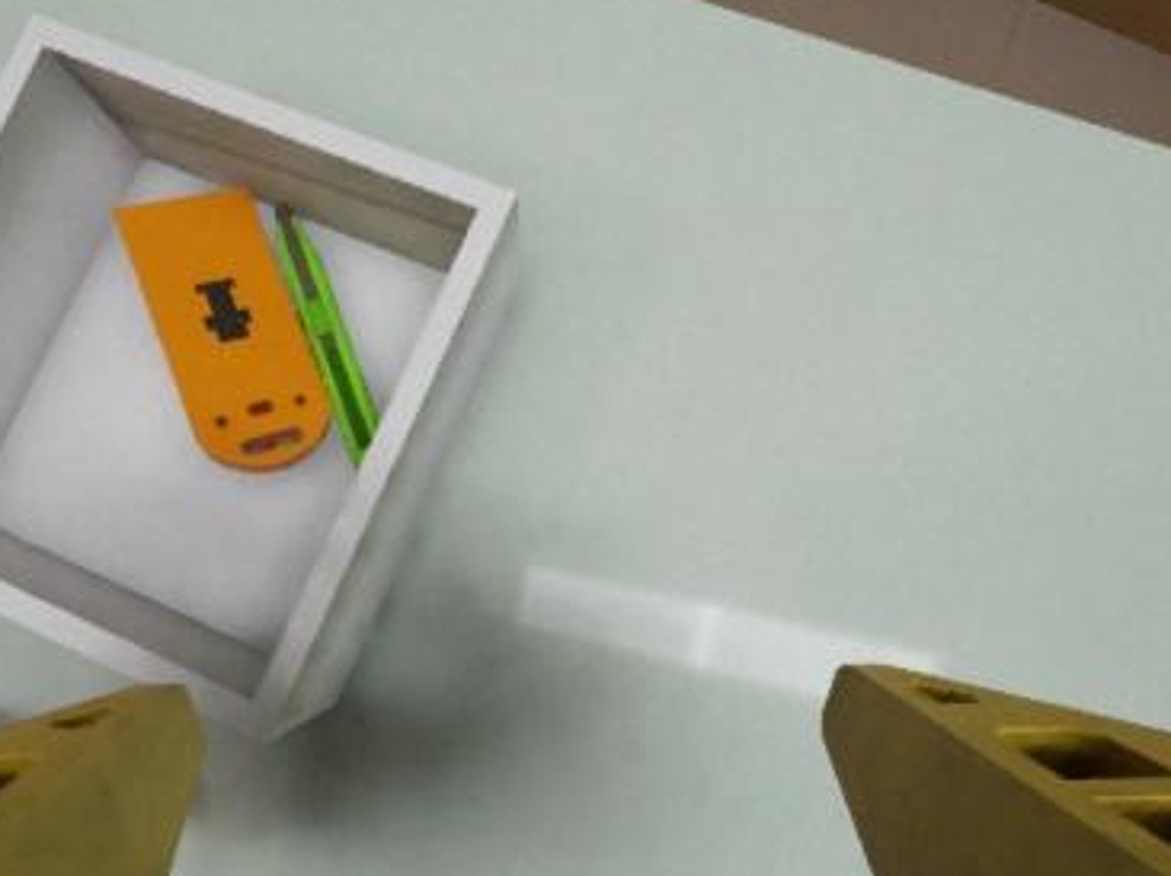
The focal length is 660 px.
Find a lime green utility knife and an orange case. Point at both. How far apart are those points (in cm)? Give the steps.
Lime green utility knife: at (292, 250), depth ≈ 23.0 cm
Orange case: at (203, 318), depth ≈ 21.8 cm
Gap across the image ≈ 3.8 cm
Depth gap = 23.0 − 21.8 = 1.2 cm
Total distance = √(gap across the image² + depth gap²) = √(3.8² + 1.2²) = 4.0 cm
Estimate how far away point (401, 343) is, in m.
0.233
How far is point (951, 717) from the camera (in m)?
0.074
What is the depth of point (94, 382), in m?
0.240
